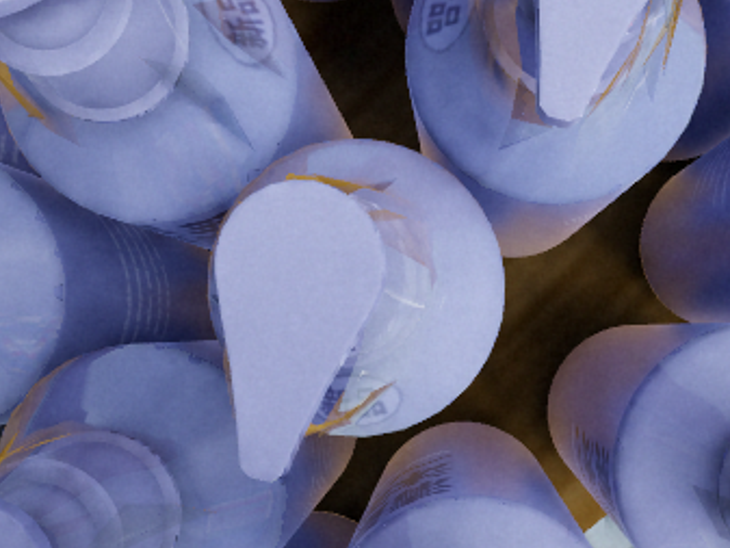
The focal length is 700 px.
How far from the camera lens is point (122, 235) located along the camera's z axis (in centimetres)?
25.3

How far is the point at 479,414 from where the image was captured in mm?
327

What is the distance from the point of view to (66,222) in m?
0.22

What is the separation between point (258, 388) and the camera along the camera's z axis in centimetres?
12.4

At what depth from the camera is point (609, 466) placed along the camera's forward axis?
7.19 inches

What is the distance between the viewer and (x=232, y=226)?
127 millimetres

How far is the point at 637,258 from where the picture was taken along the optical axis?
0.32 metres

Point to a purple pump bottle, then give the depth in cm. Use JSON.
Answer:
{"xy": [341, 343], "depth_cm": 12.2}

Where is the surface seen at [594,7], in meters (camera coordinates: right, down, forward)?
(0.041, -0.044, 0.121)

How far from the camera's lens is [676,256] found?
266 millimetres
